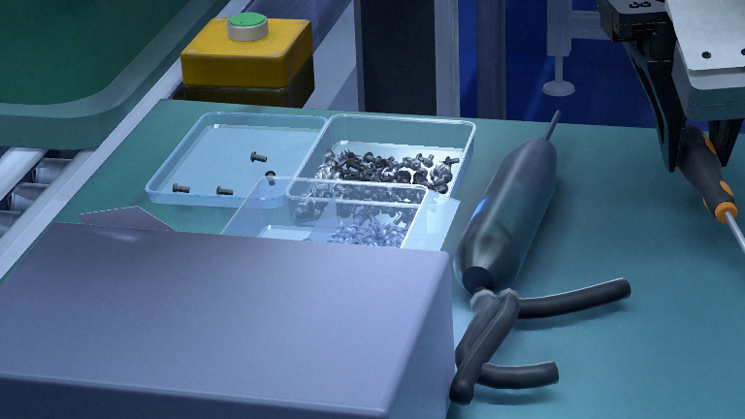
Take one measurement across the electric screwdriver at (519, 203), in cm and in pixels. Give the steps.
Real size: about 3.5 cm
Edges: (486, 189), (544, 214)
Size in the image = sqrt((544 - 486)^2 + (214 - 189)^2) = 63 px
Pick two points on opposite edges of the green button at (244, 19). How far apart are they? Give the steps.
Real size: about 2.5 cm
Edges: (228, 19), (264, 19)
Size in the image = 264 - 228 = 36 px
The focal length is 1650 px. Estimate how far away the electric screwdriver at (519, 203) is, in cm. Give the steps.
Depth = focal length * real size / size in the image = 1650 * 3.5 / 63 = 91.7 cm
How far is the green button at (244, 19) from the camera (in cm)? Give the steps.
Depth = focal length * real size / size in the image = 1650 * 2.5 / 36 = 114.6 cm
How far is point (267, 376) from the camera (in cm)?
65.2
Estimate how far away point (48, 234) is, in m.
0.768
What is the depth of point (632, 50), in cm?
90.4
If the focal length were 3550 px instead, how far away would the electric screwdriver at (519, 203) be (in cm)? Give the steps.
Depth = focal length * real size / size in the image = 3550 * 3.5 / 63 = 197.2 cm
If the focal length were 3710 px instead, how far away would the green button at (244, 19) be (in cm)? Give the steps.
Depth = focal length * real size / size in the image = 3710 * 2.5 / 36 = 257.6 cm
